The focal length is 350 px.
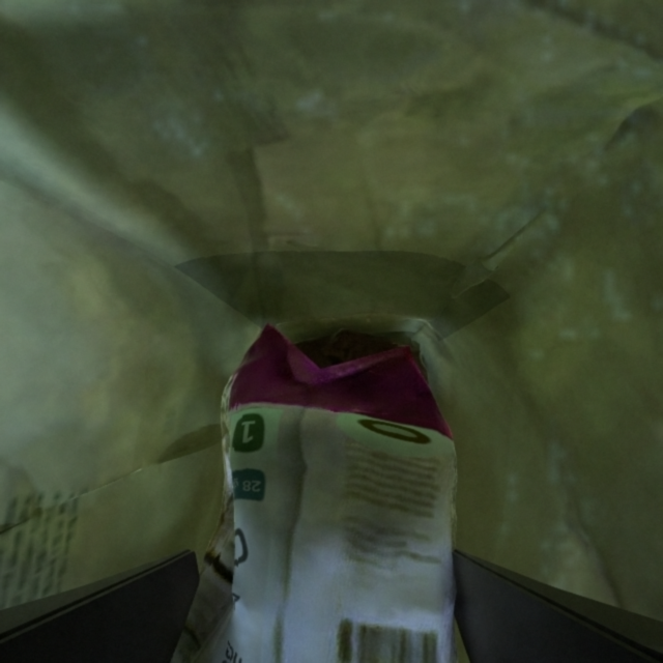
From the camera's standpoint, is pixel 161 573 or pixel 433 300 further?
pixel 433 300

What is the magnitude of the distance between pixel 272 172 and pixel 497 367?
12.1cm

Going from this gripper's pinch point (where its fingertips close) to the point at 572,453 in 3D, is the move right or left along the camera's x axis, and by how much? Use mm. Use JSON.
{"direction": "right", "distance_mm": 74}

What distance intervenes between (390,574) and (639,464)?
0.065 metres

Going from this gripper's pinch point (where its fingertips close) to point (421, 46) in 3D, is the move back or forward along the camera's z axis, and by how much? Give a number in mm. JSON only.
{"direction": "back", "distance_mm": 38}

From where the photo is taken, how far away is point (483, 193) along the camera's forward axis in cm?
10.2

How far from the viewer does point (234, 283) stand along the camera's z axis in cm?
16.2

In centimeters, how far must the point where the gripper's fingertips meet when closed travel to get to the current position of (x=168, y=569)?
3.9

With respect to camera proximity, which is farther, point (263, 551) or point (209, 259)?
point (209, 259)

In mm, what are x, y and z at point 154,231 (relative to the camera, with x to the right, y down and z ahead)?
(-57, -32, 114)

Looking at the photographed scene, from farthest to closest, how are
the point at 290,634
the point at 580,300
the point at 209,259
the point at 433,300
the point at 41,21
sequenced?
the point at 433,300 → the point at 209,259 → the point at 580,300 → the point at 290,634 → the point at 41,21

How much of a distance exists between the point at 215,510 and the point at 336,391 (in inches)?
5.41

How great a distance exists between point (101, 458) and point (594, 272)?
155 mm

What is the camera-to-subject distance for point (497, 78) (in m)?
0.064

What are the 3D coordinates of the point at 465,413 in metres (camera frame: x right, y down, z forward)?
(0.071, 0.044, 0.186)

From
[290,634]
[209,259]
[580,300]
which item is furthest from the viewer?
[209,259]

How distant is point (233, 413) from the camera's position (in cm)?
10.4

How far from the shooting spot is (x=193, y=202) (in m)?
0.101

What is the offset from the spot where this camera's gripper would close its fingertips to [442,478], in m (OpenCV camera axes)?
(0.035, -0.021, 0.004)

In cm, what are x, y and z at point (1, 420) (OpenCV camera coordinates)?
(-8.1, 2.2, 8.6)

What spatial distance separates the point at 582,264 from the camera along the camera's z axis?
98 millimetres

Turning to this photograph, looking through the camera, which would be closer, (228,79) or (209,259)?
(228,79)

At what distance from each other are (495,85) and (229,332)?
5.84 inches

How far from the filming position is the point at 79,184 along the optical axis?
83 mm

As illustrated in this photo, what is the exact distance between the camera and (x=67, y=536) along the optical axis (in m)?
0.103

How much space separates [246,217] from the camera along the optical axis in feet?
0.368

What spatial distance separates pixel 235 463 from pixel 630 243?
0.110 m
